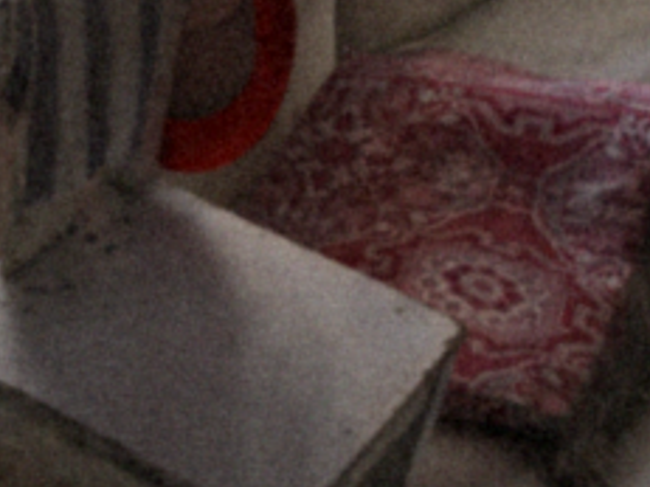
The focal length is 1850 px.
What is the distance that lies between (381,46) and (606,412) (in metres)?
0.589

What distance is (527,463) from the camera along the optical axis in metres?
1.444

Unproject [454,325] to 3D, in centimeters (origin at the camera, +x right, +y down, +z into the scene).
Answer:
(8.9, 5.6, 129.2)

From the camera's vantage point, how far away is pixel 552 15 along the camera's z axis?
6.650 ft

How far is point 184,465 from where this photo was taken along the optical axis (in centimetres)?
112.2

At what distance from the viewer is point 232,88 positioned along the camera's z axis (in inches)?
51.63

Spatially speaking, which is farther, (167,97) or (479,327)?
(479,327)

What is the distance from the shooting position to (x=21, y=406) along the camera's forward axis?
1165mm

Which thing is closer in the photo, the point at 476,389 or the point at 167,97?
the point at 167,97

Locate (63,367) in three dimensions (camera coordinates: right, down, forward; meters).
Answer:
(-0.167, 0.079, 1.175)

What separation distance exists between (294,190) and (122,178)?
311mm

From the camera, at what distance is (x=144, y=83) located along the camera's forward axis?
1.197 metres

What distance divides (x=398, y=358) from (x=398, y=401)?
4.4 centimetres

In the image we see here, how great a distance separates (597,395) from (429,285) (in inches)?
6.37

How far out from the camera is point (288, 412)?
118.3cm

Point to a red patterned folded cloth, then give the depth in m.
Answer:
[533, 181], 1.614 m

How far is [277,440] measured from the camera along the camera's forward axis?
1159 millimetres

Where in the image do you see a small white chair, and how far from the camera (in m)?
[274, 384], 1.203 m
